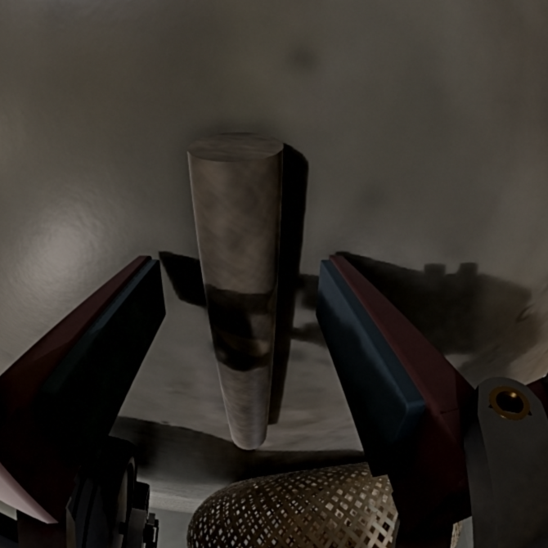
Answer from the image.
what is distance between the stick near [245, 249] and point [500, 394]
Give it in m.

0.056 m

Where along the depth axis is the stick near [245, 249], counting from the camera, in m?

0.067 m

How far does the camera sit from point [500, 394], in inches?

1.1 in

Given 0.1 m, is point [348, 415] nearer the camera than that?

no

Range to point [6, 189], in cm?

7.1 cm

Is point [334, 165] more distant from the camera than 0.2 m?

no

